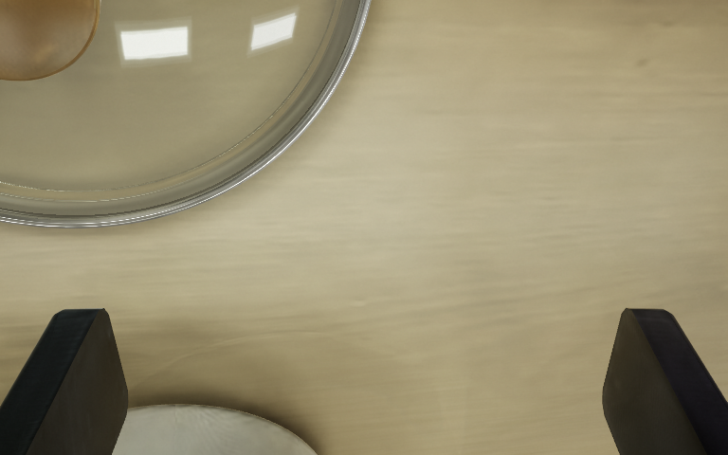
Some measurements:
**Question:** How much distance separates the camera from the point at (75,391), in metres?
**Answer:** ~0.093 m

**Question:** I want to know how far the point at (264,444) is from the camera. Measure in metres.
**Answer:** ~0.275 m

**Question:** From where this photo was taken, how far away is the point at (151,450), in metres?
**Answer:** ~0.252 m

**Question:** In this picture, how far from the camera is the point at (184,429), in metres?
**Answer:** ~0.263 m

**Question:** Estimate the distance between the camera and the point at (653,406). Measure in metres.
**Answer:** ~0.094 m

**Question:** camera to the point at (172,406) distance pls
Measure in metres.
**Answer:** ~0.272 m

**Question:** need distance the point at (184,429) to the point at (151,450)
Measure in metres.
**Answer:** ~0.015 m

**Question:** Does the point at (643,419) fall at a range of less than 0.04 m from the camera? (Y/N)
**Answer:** N

